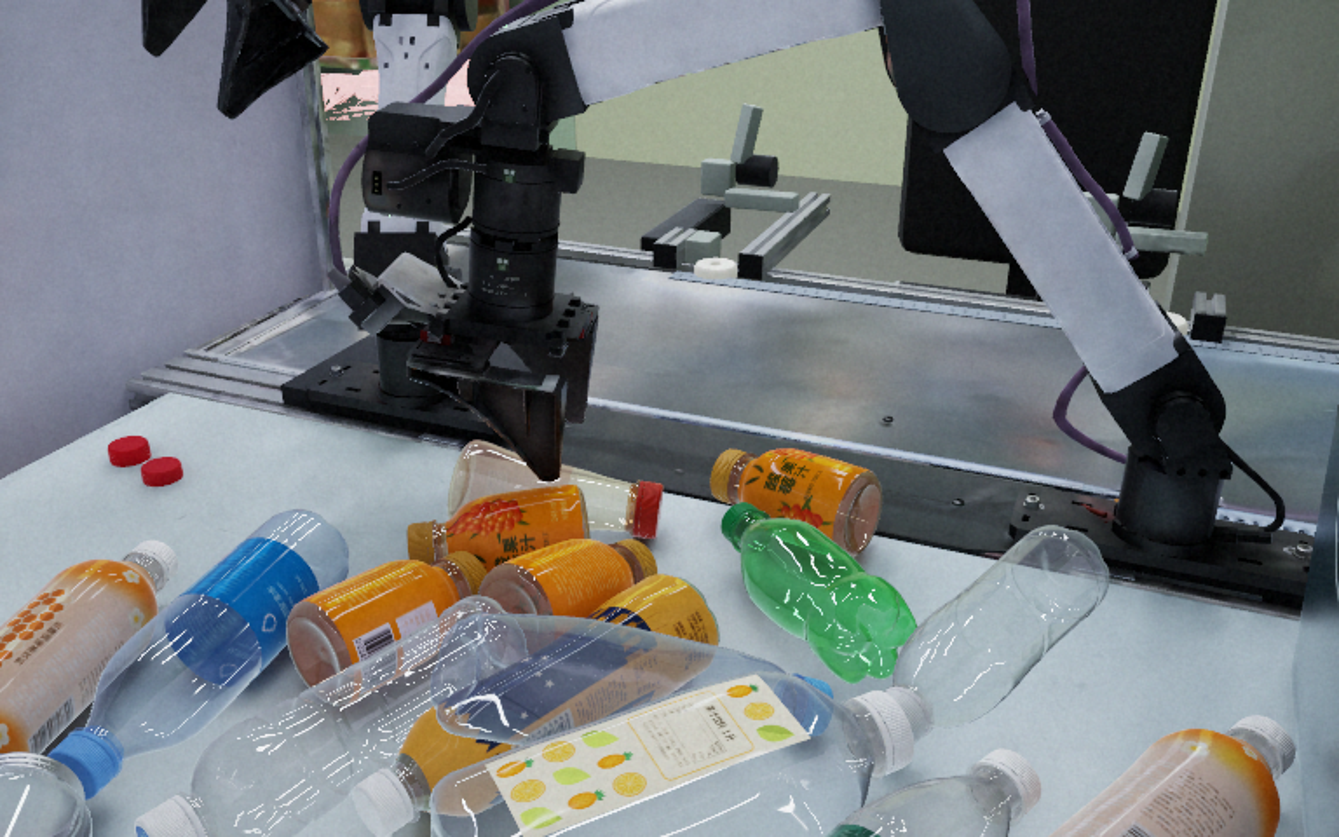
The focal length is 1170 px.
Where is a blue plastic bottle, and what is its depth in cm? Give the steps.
Position in the image: (145, 698)
Edge pixels: (172, 601), (251, 680)
Span in the image = sqrt((251 - 172)^2 + (680 - 601)^2) = 112 px
Real span ≈ 6.3 cm
Depth = focal length * real span / span in the image = 1170 * 6.3 / 112 = 65.8 cm
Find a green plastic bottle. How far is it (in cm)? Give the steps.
Position in the image: (788, 574)
Edge pixels: (784, 630), (850, 554)
Span in the image = sqrt((850 - 784)^2 + (630 - 554)^2) = 101 px
Real span ≈ 6.2 cm
Depth = focal length * real span / span in the image = 1170 * 6.2 / 101 = 71.8 cm
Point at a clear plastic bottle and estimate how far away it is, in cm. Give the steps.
Position in the image: (1059, 593)
Edge pixels: (964, 589), (1034, 666)
Span in the image = sqrt((1034 - 964)^2 + (666 - 589)^2) = 104 px
Real span ≈ 5.7 cm
Depth = focal length * real span / span in the image = 1170 * 5.7 / 104 = 64.1 cm
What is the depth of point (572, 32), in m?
0.675
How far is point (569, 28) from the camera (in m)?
0.674
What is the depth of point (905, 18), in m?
0.641
